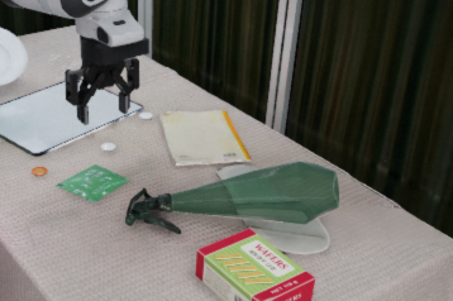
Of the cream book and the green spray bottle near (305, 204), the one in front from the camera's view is the green spray bottle.
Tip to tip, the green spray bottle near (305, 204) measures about 0.21 m.
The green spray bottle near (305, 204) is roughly 0.08 m across.
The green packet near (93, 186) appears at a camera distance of 1.21 m.
